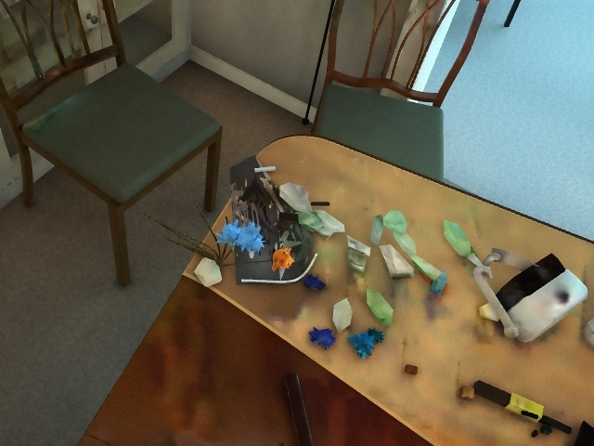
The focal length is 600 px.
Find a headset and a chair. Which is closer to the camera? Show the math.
Headset: at (529, 314), depth ≈ 110.9 cm
Chair: at (377, 124), depth ≈ 194.6 cm
Comparison: 110.9 < 194.6
Answer: headset
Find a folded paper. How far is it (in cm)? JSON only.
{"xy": [389, 221], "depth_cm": 117.1}
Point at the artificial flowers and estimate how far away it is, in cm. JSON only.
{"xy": [204, 273], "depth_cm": 112.6}
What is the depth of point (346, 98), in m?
2.004
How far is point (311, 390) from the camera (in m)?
1.035
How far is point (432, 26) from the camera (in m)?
2.002
